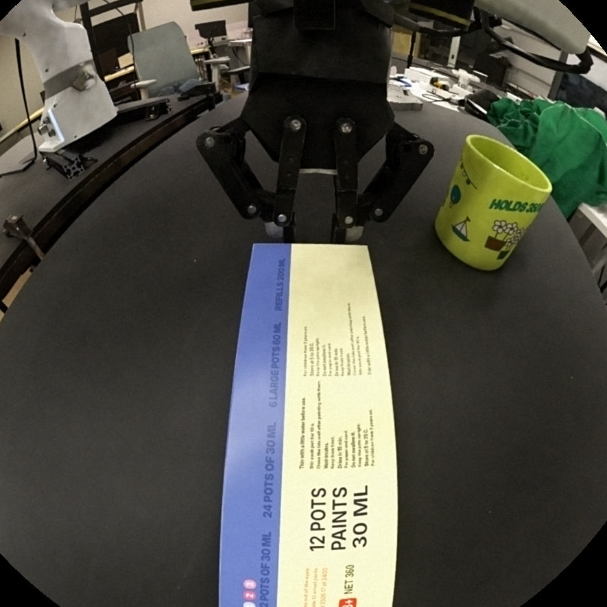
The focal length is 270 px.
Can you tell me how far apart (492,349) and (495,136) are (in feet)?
2.04

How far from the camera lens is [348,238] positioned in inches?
6.86

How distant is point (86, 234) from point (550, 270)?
1.745ft

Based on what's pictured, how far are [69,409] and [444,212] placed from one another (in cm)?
34.8

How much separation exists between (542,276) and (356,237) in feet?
0.75

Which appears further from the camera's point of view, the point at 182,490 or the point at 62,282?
the point at 62,282

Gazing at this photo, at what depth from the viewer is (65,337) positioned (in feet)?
0.54

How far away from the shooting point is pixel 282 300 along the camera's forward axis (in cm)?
14.0

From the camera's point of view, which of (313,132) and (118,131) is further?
(118,131)

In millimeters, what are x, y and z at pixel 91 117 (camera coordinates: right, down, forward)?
(-386, -335, 301)

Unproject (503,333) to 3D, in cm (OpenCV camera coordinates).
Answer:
(16.3, 2.7, 17.8)

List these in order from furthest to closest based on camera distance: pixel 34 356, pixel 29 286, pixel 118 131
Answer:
pixel 118 131
pixel 29 286
pixel 34 356

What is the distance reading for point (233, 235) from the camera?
0.23 meters

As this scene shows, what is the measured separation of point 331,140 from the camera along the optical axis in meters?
0.12

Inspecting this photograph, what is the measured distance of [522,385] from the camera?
15.4cm

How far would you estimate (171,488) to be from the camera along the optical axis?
0.12 metres

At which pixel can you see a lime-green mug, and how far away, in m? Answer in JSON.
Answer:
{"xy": [491, 206], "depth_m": 0.163}

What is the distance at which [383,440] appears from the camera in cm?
10.3
